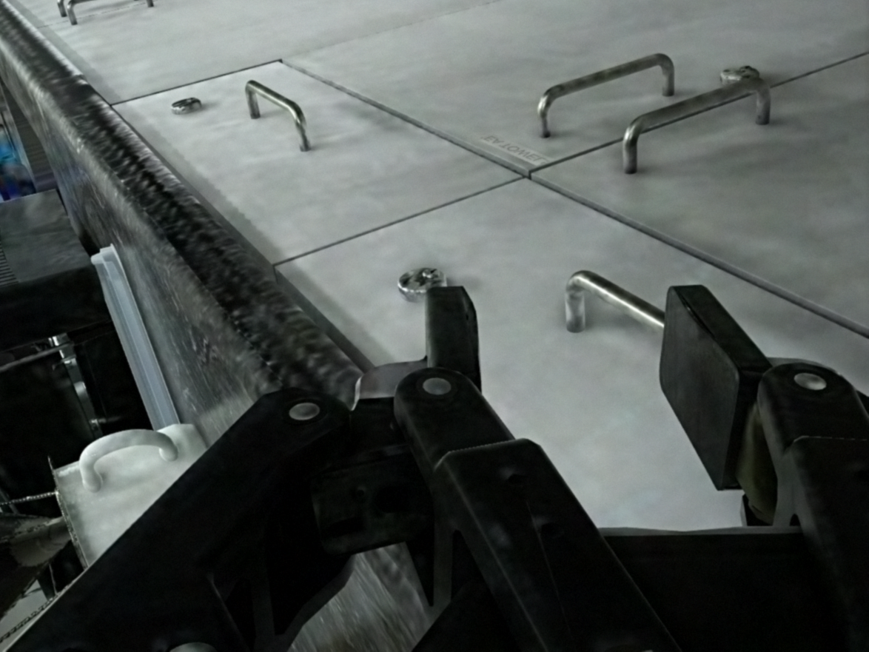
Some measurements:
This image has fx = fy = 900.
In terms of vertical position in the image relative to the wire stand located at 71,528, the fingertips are further up.
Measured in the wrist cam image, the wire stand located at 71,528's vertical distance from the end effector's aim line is 252 mm down.
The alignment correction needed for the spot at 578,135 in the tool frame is 85 mm to the right and 50 mm down.
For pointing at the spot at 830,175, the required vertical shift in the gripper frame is down.
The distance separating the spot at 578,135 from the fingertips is 411 mm.
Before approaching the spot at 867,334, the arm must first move 151 mm to the right and 74 mm down.
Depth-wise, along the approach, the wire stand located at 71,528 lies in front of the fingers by 273 mm.
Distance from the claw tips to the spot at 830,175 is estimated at 356 mm.
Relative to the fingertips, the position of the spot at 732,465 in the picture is lower.
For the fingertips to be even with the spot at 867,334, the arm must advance 155 mm.
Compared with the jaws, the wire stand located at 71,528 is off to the left.
